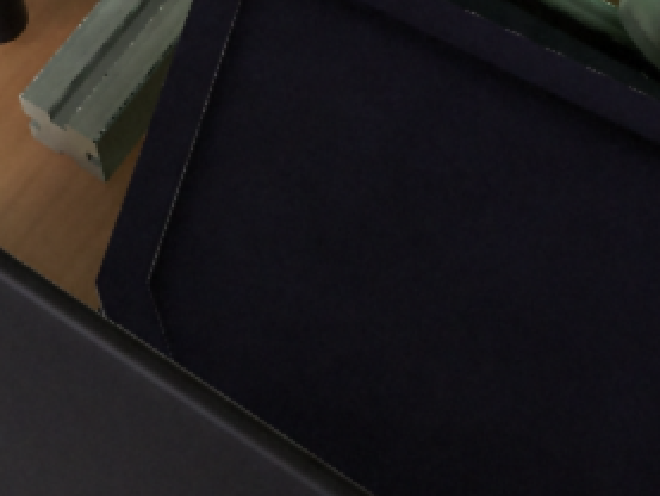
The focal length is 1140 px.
The point at (x=420, y=84) is at a depth of 15.6 inches.
From the viewpoint of this photo, the point at (x=637, y=244) is 14.9 inches away.
The range from the camera to the point at (x=337, y=144) is 15.2 inches.
Between the point at (x=489, y=5) and the point at (x=596, y=366), the one closer to the camera is the point at (x=596, y=366).
The z-distance from the camera to the point at (x=461, y=65) is 15.7 inches.
In this image, the depth of the point at (x=17, y=399) is roughly 9.8 inches.
Going straight from the point at (x=17, y=399) to the point at (x=596, y=366) covers 7.5 inches.
